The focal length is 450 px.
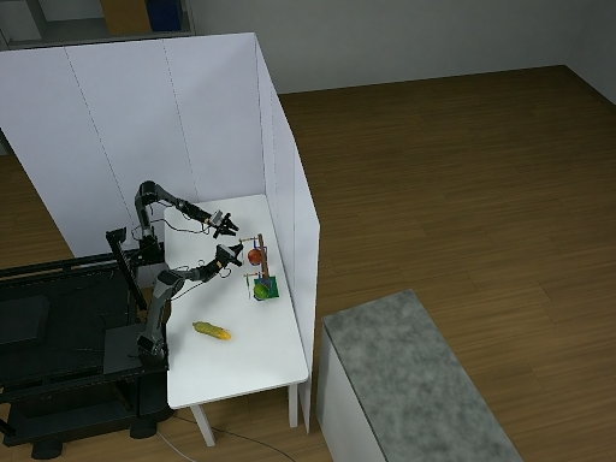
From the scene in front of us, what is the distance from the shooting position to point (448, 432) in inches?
59.95

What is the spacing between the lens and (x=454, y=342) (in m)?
2.92

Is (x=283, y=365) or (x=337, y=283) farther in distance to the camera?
(x=337, y=283)

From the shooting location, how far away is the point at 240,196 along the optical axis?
8.911 ft

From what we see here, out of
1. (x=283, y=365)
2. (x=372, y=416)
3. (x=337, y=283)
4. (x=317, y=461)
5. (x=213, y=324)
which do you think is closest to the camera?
(x=372, y=416)

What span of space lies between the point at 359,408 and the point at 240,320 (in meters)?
0.74

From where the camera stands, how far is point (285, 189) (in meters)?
1.86

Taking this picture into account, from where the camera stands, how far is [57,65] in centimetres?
194.1

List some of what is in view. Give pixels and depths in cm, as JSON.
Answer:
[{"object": "tree", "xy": [276, 291], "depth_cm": 224.3}]

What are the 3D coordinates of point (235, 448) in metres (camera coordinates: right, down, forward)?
(-0.398, 1.186, 2.457)

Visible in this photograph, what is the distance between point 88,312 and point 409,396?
1.51 m

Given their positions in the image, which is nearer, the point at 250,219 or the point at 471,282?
the point at 250,219

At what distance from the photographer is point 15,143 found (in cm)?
215.9

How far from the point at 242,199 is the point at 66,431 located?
152.1cm

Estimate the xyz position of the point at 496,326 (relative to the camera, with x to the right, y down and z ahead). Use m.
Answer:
(1.255, 0.638, 3.000)

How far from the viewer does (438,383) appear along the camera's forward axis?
164.0cm

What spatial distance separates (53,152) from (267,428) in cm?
185.1

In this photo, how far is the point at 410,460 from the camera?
1.46 meters
